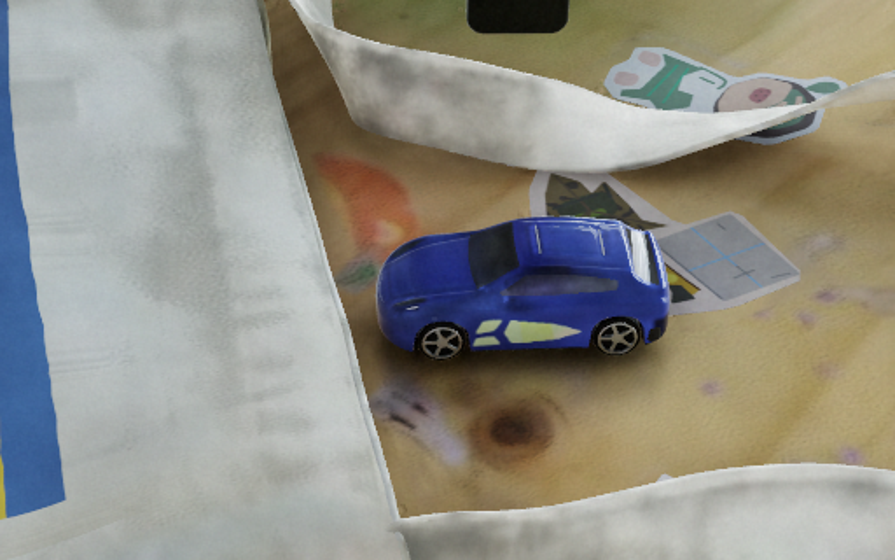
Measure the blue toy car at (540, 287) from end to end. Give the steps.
Physical size ≈ 6.9 cm
Edges: (375, 291), (667, 284)
Size in pixels = sqrt((667 - 375)^2 + (291 - 284)^2) = 292 px
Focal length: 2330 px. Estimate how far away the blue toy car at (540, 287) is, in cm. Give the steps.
Distance = focal length * physical size / size in pixels = 2330 * 6.9 / 292 = 55.1 cm
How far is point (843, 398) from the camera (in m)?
0.541
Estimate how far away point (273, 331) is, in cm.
53.5
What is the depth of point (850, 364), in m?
0.551
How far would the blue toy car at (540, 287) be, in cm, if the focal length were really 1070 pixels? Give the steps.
Distance = focal length * physical size / size in pixels = 1070 * 6.9 / 292 = 25.3 cm
